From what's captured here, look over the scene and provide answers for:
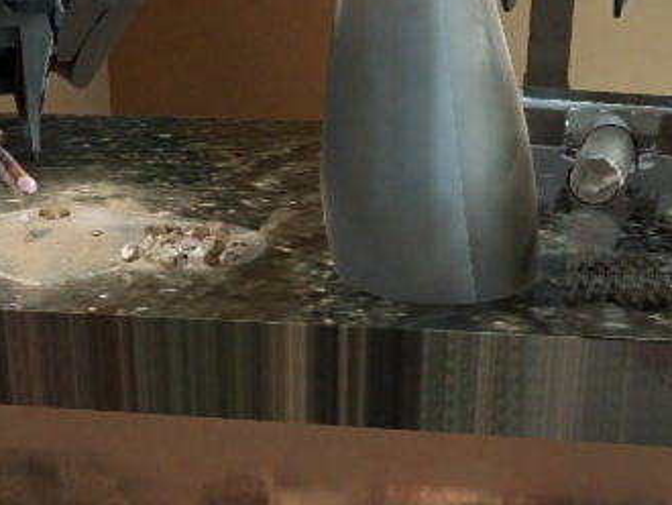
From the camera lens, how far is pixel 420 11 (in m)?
0.525

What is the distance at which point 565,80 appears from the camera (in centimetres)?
127.7

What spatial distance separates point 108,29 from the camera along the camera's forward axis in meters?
1.108

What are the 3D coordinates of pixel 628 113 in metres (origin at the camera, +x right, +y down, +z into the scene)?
(0.161, -0.077, 0.694)

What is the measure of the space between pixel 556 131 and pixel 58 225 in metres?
0.287

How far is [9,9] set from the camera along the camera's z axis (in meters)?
0.757

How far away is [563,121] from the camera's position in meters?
0.707

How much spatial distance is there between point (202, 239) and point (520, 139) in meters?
0.161

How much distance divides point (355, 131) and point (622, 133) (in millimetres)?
222

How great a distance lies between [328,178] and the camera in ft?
1.773

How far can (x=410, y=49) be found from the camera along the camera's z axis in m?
0.525

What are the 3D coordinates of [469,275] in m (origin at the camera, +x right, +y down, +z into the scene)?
(0.057, 0.010, 0.527)

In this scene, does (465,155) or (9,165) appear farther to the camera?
(9,165)

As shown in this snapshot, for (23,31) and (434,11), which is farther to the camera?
(23,31)

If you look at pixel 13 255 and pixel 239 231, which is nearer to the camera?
pixel 13 255

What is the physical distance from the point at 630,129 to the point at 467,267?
0.213 m

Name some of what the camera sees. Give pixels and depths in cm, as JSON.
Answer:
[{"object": "floor nozzle", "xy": [650, 133], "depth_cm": 69.1}, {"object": "gray tapered cylinder", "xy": [406, 94], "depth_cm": 52.4}]

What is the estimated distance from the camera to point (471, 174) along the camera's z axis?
525 mm
